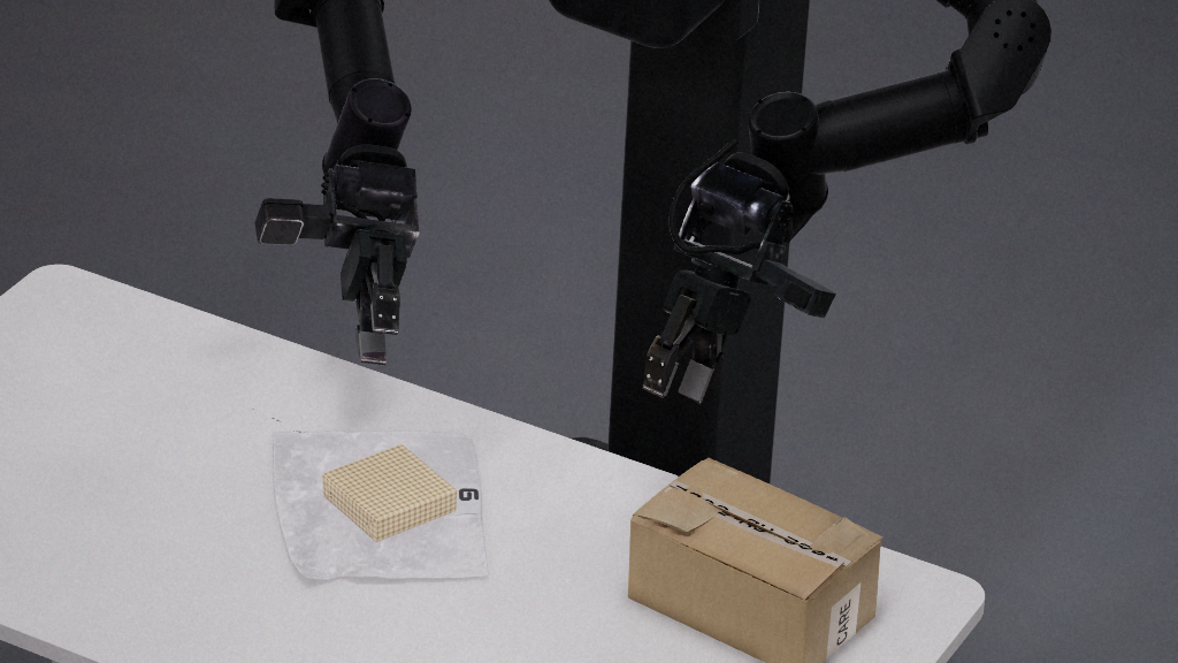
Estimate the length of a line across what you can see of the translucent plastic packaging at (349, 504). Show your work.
Actual span ≈ 21.7 cm
Endpoints: (276, 505), (481, 503)
Span in the image = √((481 − 276)² + (505 − 503)²) = 205 px
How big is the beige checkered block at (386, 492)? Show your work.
Actual span ≈ 11.0 cm
Endpoints: (340, 511), (436, 473)
Span in the image = √((436 − 340)² + (511 − 473)²) = 103 px
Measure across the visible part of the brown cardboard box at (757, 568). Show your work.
Actual span ≈ 27.1 cm
Endpoints: (631, 515), (873, 618)
Span in the image = √((873 − 631)² + (618 − 515)²) = 263 px
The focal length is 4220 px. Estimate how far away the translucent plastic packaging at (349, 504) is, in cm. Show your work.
Depth = focal length × actual span ÷ span in the image = 4220 × 21.7 ÷ 205 = 446.7 cm
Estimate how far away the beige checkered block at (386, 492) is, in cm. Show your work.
Depth = focal length × actual span ÷ span in the image = 4220 × 11.0 ÷ 103 = 450.7 cm
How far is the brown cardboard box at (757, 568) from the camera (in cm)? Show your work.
Depth = focal length × actual span ÷ span in the image = 4220 × 27.1 ÷ 263 = 434.8 cm
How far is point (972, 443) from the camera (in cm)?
605.4
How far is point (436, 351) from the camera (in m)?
6.186
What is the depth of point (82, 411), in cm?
459.7
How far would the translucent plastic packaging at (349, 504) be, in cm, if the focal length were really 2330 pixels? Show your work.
Depth = focal length × actual span ÷ span in the image = 2330 × 21.7 ÷ 205 = 246.6 cm
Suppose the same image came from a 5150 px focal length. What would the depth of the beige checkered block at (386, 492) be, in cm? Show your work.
Depth = focal length × actual span ÷ span in the image = 5150 × 11.0 ÷ 103 = 550.0 cm
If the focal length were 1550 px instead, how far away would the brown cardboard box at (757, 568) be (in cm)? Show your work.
Depth = focal length × actual span ÷ span in the image = 1550 × 27.1 ÷ 263 = 159.7 cm
